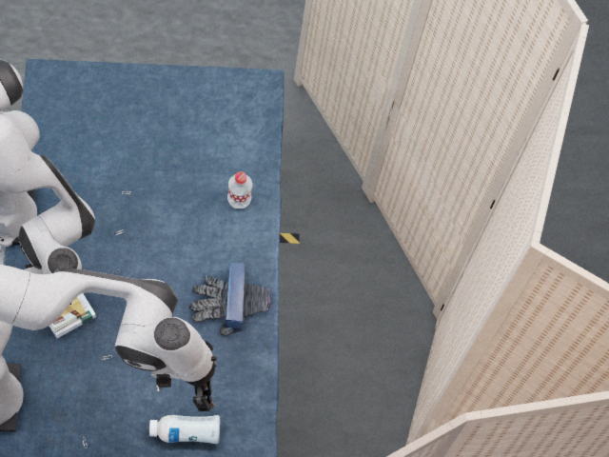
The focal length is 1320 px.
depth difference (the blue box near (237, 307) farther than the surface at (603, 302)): 0.9 metres
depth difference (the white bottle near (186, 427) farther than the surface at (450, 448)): 0.7 metres
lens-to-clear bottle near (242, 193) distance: 3.5 metres
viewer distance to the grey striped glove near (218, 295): 3.4 metres
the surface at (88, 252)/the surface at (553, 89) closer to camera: the surface at (553, 89)
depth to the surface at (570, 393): 2.9 metres
